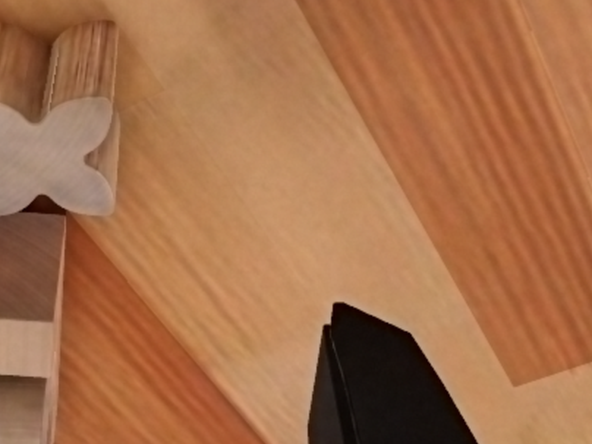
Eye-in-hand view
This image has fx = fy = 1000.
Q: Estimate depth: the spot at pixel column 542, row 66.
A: The spot at pixel column 542, row 66 sits about 185mm away.
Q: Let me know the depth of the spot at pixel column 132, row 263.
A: Roughly 207mm.
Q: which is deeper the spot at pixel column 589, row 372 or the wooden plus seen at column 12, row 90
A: It would be the spot at pixel column 589, row 372.
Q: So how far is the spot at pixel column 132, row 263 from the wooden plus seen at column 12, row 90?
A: Looks like 62mm.
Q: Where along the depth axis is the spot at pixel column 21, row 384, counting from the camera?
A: I'd estimate 182mm.
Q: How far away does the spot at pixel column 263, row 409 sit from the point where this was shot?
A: About 243mm.
